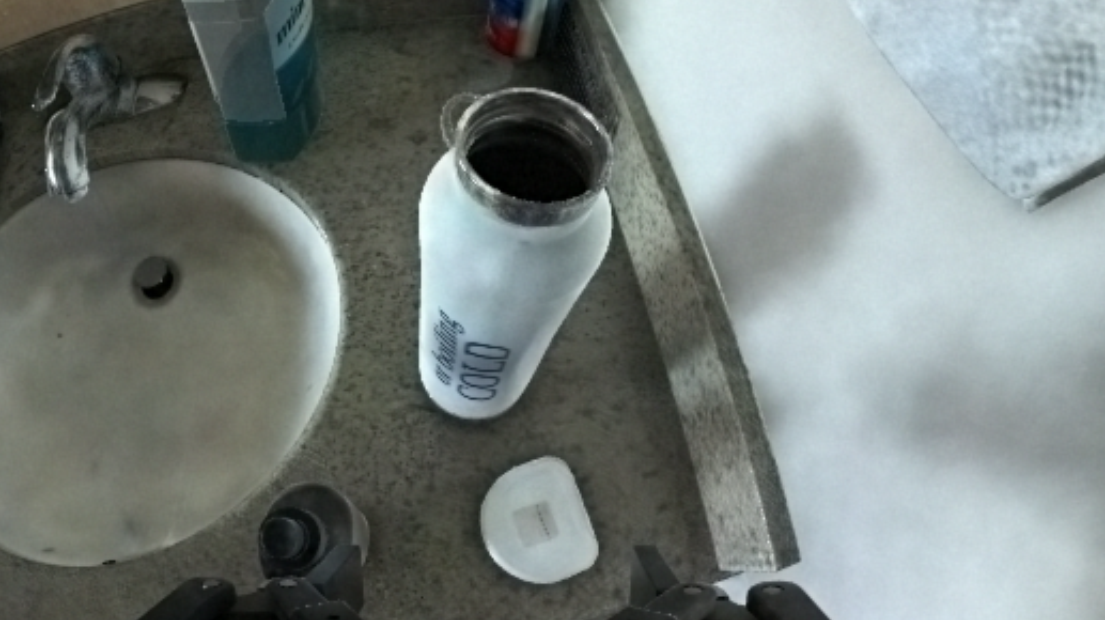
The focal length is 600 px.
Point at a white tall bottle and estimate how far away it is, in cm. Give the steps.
Location: (550, 172)
Edge pixels: (421, 255), (604, 255)
Size in the image = 604 - 421 = 183 px
Real size ~ 6.7 cm
Depth = focal length * real size / size in the image = 600 * 6.7 / 183 = 22.0 cm
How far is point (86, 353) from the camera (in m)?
0.503
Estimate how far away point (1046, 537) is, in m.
0.162
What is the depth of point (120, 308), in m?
0.532
